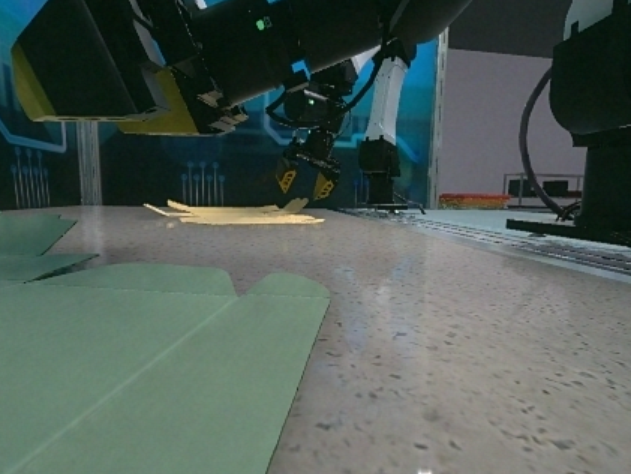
**Question:** What's the camera's distance to point column 159, row 194?
**Answer:** 1100 millimeters

**Question:** What's the range from the camera to point column 168, row 318?
**Answer:** 125 millimeters

**Question:** Looking at this photo, what's the depth of the yellow cardboard box at column 218, row 210?
**Answer:** 770 millimeters

**Question:** Point column 149, row 176 is further than point column 430, row 33 by how much?
**Answer:** 838 millimeters

**Question:** Check whether the distance from the camera to point column 116, row 146 is below 1600 millimeters. (yes/no)
**Answer:** yes

